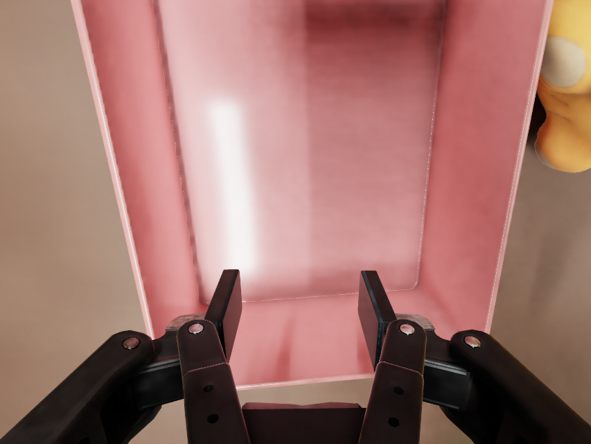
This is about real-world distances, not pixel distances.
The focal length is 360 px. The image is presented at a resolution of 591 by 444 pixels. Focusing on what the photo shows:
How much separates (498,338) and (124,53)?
438 millimetres

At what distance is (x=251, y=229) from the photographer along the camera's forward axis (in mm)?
322

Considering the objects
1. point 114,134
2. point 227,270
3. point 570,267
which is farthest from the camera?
point 570,267

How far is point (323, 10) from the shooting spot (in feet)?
0.867

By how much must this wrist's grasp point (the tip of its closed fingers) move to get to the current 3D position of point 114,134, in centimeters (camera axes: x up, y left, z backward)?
(7.6, 10.0, -3.3)

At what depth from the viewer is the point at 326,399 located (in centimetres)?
40.8

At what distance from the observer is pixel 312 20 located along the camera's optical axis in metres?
0.266

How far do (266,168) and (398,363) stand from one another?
227mm

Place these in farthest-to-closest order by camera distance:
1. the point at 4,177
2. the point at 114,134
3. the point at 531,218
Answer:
the point at 531,218, the point at 4,177, the point at 114,134

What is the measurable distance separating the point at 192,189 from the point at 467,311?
243 mm

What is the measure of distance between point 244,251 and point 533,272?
0.968ft

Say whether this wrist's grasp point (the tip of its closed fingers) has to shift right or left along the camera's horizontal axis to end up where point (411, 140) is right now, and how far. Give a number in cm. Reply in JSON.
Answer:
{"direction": "right", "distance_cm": 9.6}

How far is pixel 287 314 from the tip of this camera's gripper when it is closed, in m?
0.177

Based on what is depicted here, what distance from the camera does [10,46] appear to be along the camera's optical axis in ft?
0.855

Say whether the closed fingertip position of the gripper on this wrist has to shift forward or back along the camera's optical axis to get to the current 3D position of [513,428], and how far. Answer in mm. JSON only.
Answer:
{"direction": "back", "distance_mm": 73}

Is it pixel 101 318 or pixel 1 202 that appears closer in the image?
pixel 1 202

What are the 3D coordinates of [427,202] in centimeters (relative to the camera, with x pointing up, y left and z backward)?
(1.8, -11.9, -32.4)

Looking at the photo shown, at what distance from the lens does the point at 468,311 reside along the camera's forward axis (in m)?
0.276

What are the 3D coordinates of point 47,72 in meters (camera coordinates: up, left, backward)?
(0.111, 0.185, -0.268)

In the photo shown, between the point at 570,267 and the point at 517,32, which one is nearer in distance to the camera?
the point at 517,32

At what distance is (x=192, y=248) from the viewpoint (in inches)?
12.81

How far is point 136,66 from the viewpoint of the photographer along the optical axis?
0.226 metres

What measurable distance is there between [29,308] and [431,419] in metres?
0.453

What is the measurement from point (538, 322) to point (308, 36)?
0.379 m

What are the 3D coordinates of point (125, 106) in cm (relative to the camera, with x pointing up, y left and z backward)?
(6.7, 9.9, -20.9)

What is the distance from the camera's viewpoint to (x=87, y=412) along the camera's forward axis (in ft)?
0.285

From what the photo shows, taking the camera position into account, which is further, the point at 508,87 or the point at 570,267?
the point at 570,267
